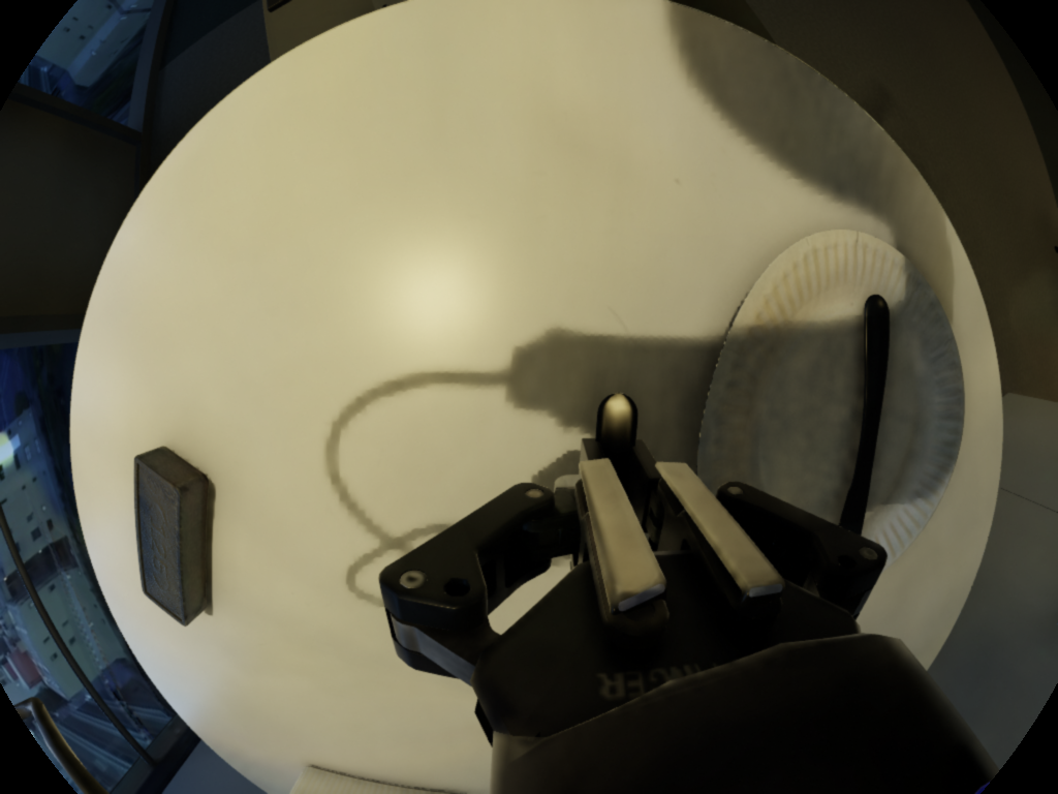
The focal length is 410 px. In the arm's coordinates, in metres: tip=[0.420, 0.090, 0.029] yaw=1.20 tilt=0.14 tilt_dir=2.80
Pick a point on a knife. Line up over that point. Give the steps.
Knife: pixel (873, 359)
Spot straight below the gripper: (598, 443)
Gap right in the picture ≈ 0.164 m
Gap up in the picture ≈ 0.051 m
Picture right, in the arm's axes = (cos(yaw), sin(yaw)) = (cos(1.20), sin(1.20)) = (0.362, 0.932)
Picture up, in the arm's axes = (-sin(yaw), cos(yaw)) = (-0.932, 0.362)
Move = gap right × picture right + gap up × picture up = 0.164 × (0.362, 0.932) + 0.051 × (-0.932, 0.362) = (0.012, 0.171) m
Goal = tip + move = (0.420, 0.090) + (0.012, 0.171) = (0.432, 0.261) m
Distance to move = √(0.012² + 0.171²) = 0.171 m
Lined up already (within 0.02 m)? 0.171 ≥ 0.02, so no
